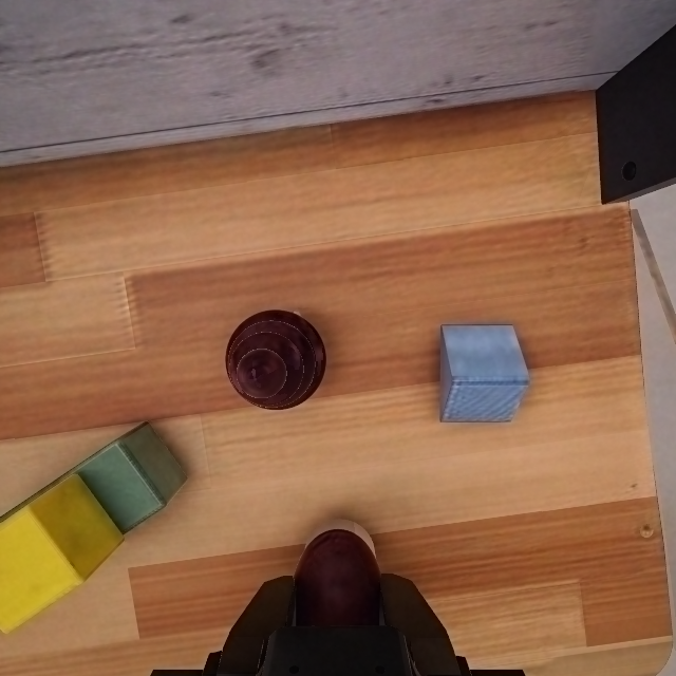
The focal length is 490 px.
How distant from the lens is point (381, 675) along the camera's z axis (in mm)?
91

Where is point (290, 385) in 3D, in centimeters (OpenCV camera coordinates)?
(-1.3, 1.3, 14.0)

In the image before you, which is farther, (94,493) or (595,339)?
(595,339)

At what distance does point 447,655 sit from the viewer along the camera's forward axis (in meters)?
0.127

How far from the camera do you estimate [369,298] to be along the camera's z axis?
19.8 cm

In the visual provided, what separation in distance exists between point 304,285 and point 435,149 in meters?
0.075

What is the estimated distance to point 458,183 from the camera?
7.70 inches

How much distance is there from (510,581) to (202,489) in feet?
0.440

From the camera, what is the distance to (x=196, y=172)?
194mm

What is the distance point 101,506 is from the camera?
173mm

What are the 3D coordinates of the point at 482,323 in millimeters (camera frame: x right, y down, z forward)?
(58, -6, 199)

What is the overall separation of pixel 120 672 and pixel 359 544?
12.8 cm

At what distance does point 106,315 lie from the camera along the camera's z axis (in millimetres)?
197

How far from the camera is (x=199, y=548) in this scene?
0.669 ft

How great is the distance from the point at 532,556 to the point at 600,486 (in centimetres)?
4.0

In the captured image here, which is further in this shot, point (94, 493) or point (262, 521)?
point (262, 521)
